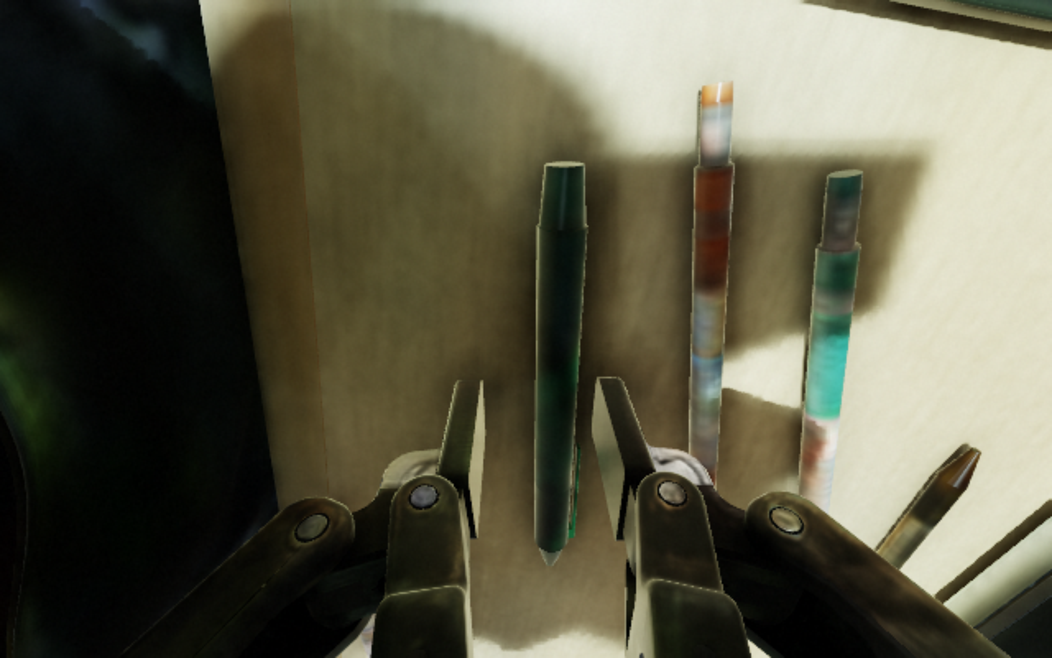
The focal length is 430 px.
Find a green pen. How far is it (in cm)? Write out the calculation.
Location: (553, 326)
Opposite edges: (535, 362), (578, 364)
Apparent span = sqrt((578 - 535)^2 + (364 - 362)^2) = 43 px
True span: about 1.1 cm
Distance from the camera = focal length * true span / apparent span = 430 * 1.1 / 43 = 11.0 cm
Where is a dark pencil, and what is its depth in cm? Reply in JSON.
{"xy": [945, 481], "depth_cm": 13.9}
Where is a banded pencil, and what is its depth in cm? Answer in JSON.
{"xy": [709, 193], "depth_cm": 9.8}
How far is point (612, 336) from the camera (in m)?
0.123
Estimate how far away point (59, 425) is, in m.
0.081
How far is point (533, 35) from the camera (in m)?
0.091
